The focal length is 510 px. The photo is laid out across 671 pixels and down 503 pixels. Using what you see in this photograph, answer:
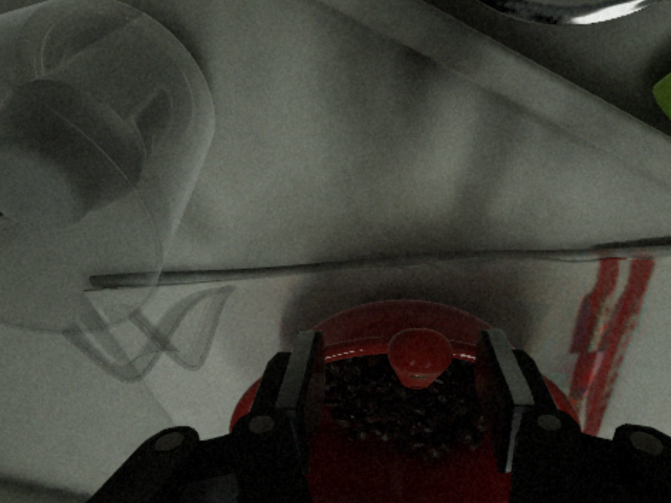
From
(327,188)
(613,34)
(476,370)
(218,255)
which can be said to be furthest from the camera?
(218,255)

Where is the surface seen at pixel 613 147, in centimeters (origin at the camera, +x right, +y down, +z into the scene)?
(9.4, -3.5, 16.7)

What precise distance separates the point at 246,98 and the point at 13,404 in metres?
0.274

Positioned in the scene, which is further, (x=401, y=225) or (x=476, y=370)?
(x=401, y=225)

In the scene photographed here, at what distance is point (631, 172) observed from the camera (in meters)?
0.197

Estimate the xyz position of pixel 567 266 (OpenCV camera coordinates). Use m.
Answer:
(0.106, 0.007, 0.222)

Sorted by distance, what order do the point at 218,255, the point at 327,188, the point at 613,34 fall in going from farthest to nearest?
the point at 218,255, the point at 327,188, the point at 613,34

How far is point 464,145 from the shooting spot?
19.9cm

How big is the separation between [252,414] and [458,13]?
0.146 m

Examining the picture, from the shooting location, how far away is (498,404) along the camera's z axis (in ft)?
0.391

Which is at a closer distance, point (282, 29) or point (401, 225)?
point (282, 29)

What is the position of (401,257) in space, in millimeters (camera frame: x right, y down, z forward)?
(32, 4, 235)

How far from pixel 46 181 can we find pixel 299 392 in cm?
8.6

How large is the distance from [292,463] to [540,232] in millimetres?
165

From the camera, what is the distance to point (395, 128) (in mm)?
199

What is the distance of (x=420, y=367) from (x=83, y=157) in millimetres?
106

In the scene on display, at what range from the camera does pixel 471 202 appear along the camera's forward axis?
0.704 ft

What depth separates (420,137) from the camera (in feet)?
0.655

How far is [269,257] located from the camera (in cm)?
24.5

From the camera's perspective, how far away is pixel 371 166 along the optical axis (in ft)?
0.689

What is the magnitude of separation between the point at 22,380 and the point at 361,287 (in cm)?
22.6

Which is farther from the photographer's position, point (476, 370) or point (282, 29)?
point (282, 29)

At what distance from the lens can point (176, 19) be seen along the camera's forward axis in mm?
185
